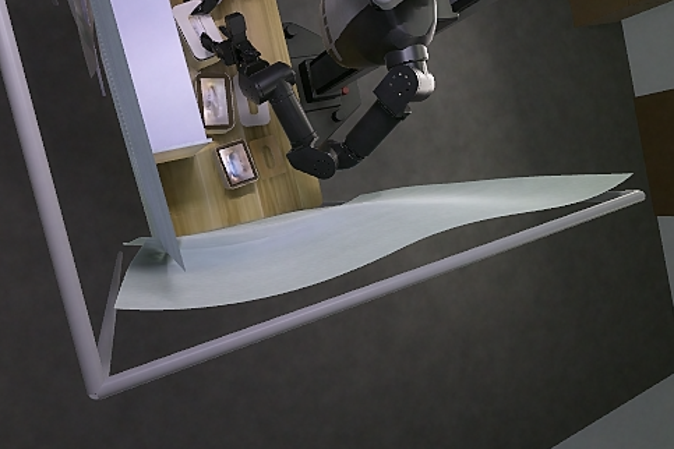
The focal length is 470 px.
Q: Give me the width of the tissue box located at (232, 172), please.
A: 0.2 m B: 0.1 m
A: B: 0.1 m
